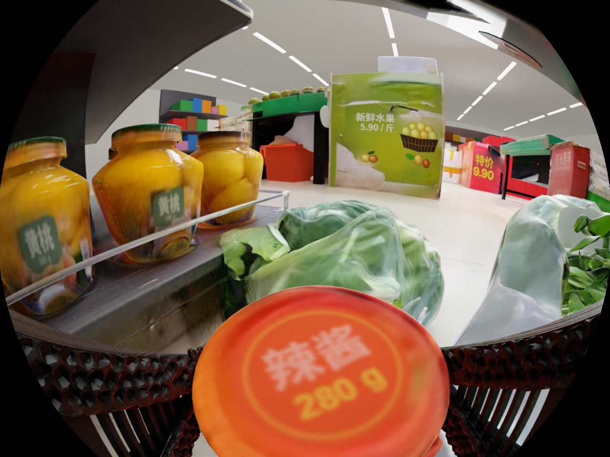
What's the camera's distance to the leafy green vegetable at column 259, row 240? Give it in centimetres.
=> About 24.3 cm
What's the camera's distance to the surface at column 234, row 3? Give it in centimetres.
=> About 17.0 cm
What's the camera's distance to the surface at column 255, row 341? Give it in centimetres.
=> About 6.6 cm
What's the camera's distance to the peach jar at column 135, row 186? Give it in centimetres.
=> About 13.6 cm
